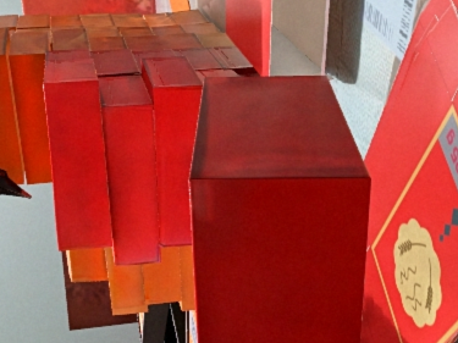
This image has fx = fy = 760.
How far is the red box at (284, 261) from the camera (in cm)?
19.2
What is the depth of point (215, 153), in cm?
20.0
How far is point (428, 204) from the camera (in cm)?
42.8
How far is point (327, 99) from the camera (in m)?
0.240
